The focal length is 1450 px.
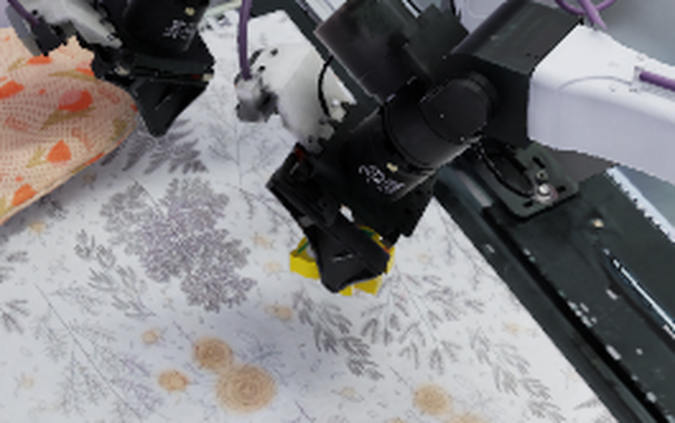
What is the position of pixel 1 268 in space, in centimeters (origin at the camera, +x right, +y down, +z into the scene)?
(-26.7, 4.6, 116.4)

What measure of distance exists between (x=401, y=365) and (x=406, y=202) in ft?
0.57

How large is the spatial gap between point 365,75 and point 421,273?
0.30 meters

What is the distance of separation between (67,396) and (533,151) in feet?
1.50

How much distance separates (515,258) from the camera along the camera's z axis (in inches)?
47.95

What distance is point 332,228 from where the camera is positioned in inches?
39.09

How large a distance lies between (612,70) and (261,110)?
0.26 metres

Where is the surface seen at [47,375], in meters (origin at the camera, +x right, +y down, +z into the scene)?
(-0.218, 0.124, 1.099)

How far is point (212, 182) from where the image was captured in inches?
48.82

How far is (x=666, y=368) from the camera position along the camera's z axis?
1.14 metres

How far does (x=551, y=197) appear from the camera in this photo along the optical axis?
1.23 metres

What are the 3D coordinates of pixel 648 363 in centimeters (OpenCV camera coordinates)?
(24.7, 12.0, 114.1)

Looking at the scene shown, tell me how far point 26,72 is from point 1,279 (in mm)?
182

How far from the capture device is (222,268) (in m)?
1.18

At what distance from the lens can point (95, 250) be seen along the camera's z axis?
1182 mm

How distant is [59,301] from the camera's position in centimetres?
114.6

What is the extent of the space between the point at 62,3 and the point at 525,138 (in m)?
0.42

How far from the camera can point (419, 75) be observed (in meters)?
0.90
